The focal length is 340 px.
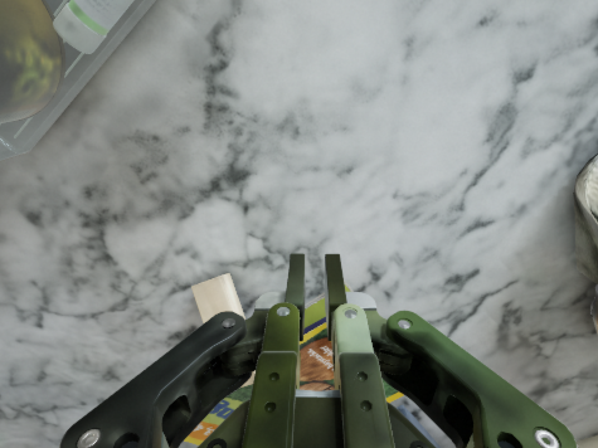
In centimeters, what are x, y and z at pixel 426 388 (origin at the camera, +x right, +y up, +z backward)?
(4.6, -5.9, -12.0)

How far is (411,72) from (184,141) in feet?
0.46

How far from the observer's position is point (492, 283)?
10.15 inches

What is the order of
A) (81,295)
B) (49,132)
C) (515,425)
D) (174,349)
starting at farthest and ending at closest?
1. (81,295)
2. (49,132)
3. (174,349)
4. (515,425)

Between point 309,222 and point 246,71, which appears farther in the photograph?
point 309,222

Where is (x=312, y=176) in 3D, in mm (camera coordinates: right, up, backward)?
(9, 30, -223)

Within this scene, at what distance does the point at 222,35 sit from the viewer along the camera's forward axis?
19.1 centimetres

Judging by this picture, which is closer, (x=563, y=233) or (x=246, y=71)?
(x=246, y=71)

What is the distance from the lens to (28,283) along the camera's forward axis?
256 mm

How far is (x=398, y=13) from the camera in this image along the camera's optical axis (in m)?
0.19

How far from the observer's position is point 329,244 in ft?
0.80

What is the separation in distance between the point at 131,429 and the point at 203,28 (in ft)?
0.62

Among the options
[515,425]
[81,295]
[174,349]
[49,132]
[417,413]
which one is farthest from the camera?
[417,413]

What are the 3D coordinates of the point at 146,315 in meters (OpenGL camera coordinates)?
(-0.118, -0.071, -0.268)

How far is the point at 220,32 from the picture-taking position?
0.625ft

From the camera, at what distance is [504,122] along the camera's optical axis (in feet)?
0.69

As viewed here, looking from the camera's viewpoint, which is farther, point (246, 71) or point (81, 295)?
point (81, 295)

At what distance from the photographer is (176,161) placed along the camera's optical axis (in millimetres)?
220

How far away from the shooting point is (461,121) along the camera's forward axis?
20.9 centimetres

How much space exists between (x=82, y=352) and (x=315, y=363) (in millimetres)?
190

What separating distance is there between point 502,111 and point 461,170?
4.1cm

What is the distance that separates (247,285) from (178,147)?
108mm

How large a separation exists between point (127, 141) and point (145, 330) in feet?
0.49
